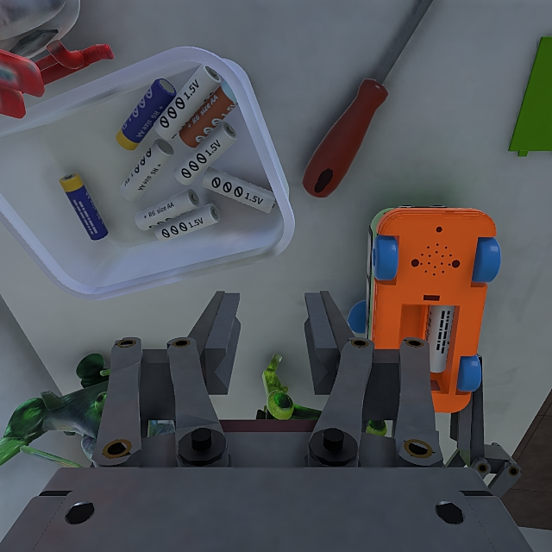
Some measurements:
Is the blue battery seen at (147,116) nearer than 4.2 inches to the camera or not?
no
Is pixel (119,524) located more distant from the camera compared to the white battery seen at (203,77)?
no
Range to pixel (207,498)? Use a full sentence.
The camera is separated from pixel (207,498) by 2.8 inches.
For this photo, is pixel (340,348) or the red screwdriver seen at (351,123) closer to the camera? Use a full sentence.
Looking at pixel (340,348) and the red screwdriver seen at (351,123), what sits nearer the lens is pixel (340,348).
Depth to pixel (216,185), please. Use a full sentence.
The depth of pixel (216,185) is 10.6 inches.
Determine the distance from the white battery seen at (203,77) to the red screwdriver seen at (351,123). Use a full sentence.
The vector from the white battery seen at (203,77) to the red screwdriver seen at (351,123) has a length of 3.4 inches.
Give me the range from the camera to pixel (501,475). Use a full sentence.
Pixel (501,475) appears at a camera distance of 10.2 inches.
